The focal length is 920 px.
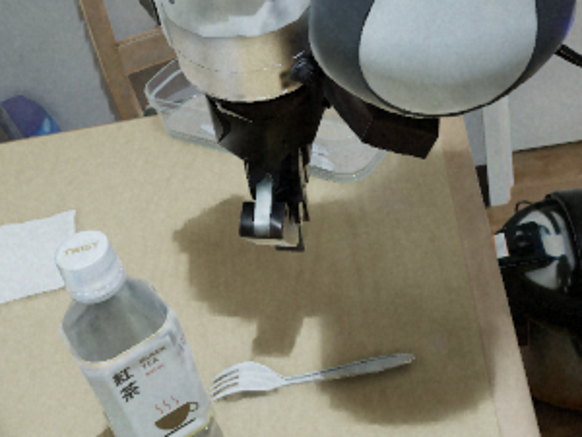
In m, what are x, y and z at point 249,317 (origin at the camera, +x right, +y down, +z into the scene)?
(-0.032, 0.076, 0.714)

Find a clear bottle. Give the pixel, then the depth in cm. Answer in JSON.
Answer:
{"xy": [161, 410], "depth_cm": 51.9}

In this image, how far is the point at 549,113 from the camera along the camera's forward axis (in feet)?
6.255

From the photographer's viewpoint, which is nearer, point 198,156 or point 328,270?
point 328,270

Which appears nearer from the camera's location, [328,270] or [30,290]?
[328,270]

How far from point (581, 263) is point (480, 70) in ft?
3.498

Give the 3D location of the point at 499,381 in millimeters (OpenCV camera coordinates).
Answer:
(138, 108, 626)

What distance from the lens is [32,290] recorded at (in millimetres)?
784

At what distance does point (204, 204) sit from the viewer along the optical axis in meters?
0.829

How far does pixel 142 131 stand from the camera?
941 mm

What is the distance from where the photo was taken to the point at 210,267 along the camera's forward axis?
0.766 meters

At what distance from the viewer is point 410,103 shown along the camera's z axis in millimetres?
363

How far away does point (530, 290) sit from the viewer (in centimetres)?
137.8

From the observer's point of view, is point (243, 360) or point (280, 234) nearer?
point (280, 234)

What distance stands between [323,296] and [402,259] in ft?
0.228

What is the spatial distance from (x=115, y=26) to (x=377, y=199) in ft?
3.173

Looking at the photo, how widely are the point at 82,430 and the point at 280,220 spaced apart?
0.793 feet

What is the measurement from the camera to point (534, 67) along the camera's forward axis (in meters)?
0.358
